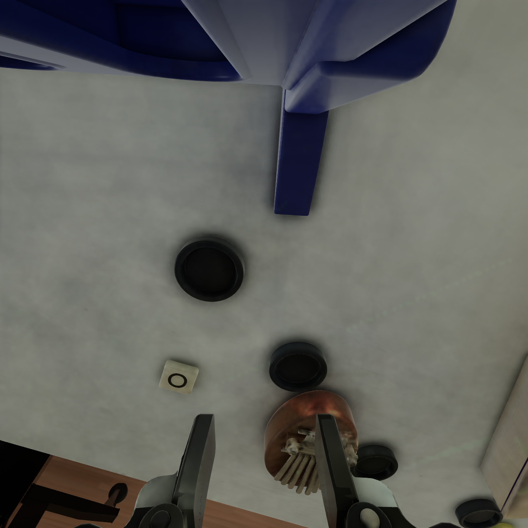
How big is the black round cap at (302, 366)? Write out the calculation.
Actual size ≈ 3.1 cm
Opposite edges: (268, 366), (327, 366)
Apparent size = 327 - 268 = 59 px
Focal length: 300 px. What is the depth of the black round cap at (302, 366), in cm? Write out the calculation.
Distance from the camera = focal length × actual size / apparent size = 300 × 3.1 / 59 = 15.8 cm
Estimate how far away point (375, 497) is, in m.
0.094
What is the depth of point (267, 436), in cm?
18.2
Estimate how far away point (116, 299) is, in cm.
15.2
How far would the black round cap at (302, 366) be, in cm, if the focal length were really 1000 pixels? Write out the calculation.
Distance from the camera = focal length × actual size / apparent size = 1000 × 3.1 / 59 = 52.5 cm
